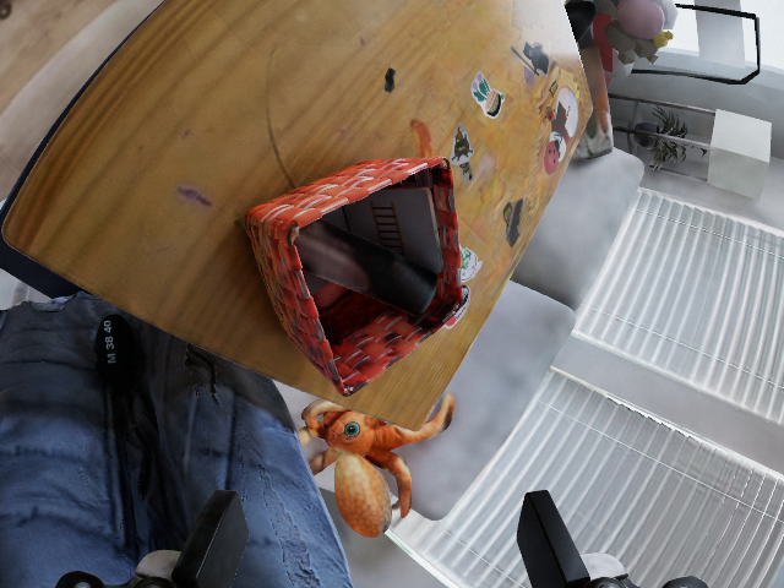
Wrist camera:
- What's the planar correction from the current tool axis to the dark elongated box at (402, 277)? [meters] Digits only. Positive means right and down.
= [0.011, -0.034]
- Robot self-check: advance 0.4 m in gripper direction; still short of the red container at (342, 311)? (yes/no)
= No.
- How far left or right, up or down, and forward or back must the fingertips move to reach the surface at (284, 108)? [meters] Digits only. Use signs: + is right and down and forward.
= [-0.070, -0.157, 0.171]
- Tell me the distance from the viewpoint to the dark elongated box at (402, 277). [meters] Digits only.
= 0.296
- How far is the surface at (276, 562) from the tool's pointing line, up or down, in the wrist camera image? [meters] Digits only. Count down as positive.
= 0.110
- Should the TCP slide left or right to align with the red container at (342, 311)?
= left
- The surface at (368, 341) sideways from the fingers: how far? [meters] Digits only. Positive means right.
= -0.015
- Side offset from my fingertips to the surface at (276, 562)? [meters] Digits only. Count right as positive.
= -0.065
